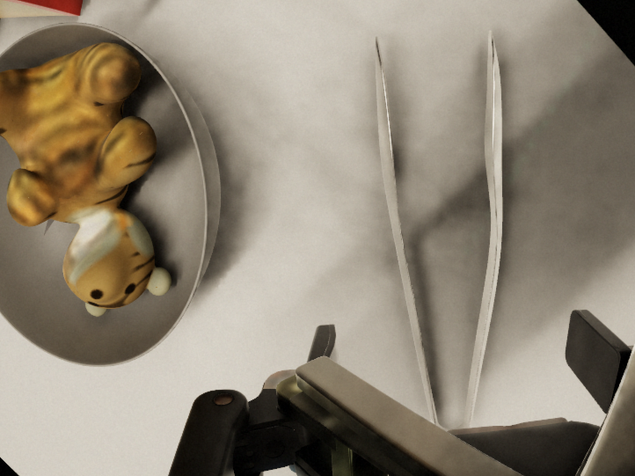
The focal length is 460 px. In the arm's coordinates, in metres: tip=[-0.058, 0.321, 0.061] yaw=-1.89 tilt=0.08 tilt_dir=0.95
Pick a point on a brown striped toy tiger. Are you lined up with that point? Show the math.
Brown striped toy tiger: at (109, 268)
Spot straight below the gripper: (437, 265)
Offset right in the picture ≈ -0.157 m
Offset up in the picture ≈ 0.020 m
Picture right, in the arm's axes = (cos(yaw), sin(yaw)) = (cos(-1.89), sin(-1.89)) = (-0.314, -0.949)
Picture up, in the arm's axes = (-sin(yaw), cos(yaw)) = (0.949, -0.314)
Move = offset right · picture right + offset up · picture up = -0.157 · (-0.314, -0.949) + 0.020 · (0.949, -0.314) = (0.068, 0.143) m
Goal = tip + move = (-0.058, 0.321) + (0.068, 0.143) = (0.010, 0.464) m
Distance to move = √(0.068² + 0.143²) = 0.158 m
Lined up (within 0.02 m)? 0.158 ≥ 0.02, so no
